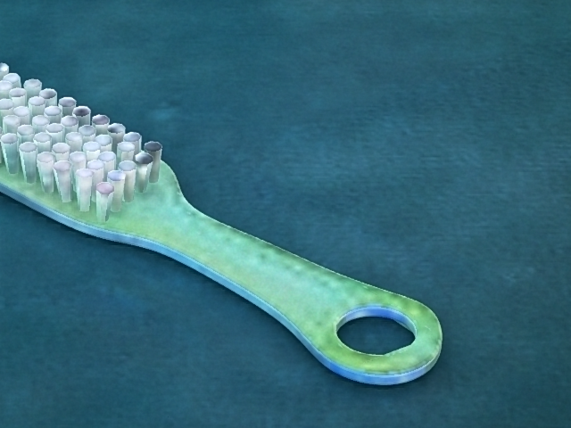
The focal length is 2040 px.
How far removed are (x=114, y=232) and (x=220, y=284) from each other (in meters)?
0.032

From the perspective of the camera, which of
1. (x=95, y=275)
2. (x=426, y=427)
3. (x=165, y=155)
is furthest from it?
(x=165, y=155)

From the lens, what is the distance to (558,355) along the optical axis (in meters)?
0.505

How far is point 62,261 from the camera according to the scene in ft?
1.732

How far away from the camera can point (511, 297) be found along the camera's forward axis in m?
0.522

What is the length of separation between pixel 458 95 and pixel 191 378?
144 millimetres

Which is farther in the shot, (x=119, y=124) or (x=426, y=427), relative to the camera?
(x=119, y=124)

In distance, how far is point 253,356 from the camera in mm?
501

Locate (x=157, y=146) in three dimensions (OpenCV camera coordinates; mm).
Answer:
(-34, -18, 541)

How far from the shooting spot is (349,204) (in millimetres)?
551

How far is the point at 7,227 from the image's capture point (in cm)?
53.8

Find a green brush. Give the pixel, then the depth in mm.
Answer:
[103,186], 527 mm

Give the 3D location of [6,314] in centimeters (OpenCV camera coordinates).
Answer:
(-7.0, 2.5, 51.1)

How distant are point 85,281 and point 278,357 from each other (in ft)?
0.186

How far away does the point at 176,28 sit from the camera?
61.7cm

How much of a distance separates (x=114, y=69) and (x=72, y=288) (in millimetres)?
100

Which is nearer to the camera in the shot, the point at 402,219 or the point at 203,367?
the point at 203,367

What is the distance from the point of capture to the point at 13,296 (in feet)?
1.694
